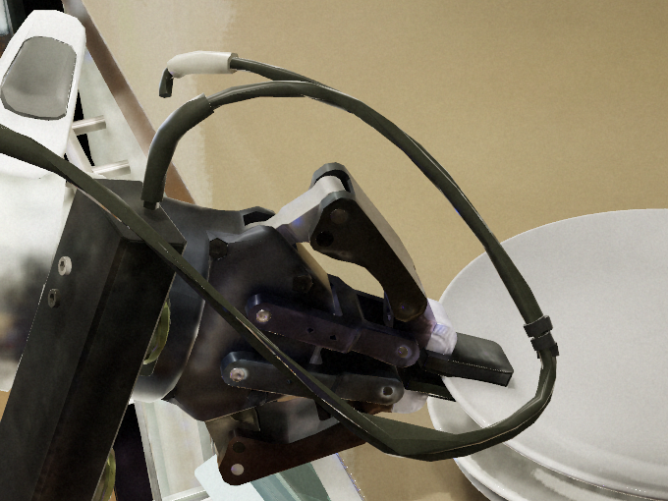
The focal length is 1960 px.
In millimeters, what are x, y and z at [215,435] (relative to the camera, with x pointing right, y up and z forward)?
(-44, -69, 732)

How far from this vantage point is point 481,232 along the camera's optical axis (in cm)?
60.2

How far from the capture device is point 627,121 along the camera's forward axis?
1.01 metres

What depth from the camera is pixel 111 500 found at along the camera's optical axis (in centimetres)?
171.7

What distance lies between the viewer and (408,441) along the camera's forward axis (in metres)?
0.59

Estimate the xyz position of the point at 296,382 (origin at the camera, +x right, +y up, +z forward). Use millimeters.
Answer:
(-11, -39, 583)

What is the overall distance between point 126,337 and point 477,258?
240mm

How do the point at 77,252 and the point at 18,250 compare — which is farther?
the point at 18,250

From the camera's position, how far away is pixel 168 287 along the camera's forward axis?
59.3 cm

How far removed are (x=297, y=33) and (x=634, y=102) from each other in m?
0.22

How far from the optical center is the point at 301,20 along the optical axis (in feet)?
3.83

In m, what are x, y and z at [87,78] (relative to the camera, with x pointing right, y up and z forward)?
(-0.175, 0.123, 1.392)

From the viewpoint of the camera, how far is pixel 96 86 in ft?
4.45

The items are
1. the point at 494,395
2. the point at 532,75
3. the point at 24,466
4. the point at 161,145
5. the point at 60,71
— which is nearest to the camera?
the point at 161,145

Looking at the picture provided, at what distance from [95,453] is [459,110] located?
47.0cm

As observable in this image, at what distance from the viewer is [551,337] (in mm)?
606

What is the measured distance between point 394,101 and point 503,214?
14.1 cm

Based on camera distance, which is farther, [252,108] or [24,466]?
[252,108]

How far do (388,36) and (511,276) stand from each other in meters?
0.55

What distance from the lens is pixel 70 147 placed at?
131.9 cm

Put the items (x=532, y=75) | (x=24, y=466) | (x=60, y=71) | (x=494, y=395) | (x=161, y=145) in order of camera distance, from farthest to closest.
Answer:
(x=532, y=75), (x=494, y=395), (x=60, y=71), (x=24, y=466), (x=161, y=145)

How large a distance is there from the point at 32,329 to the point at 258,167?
39.8cm

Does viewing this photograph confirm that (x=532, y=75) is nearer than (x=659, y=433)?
No
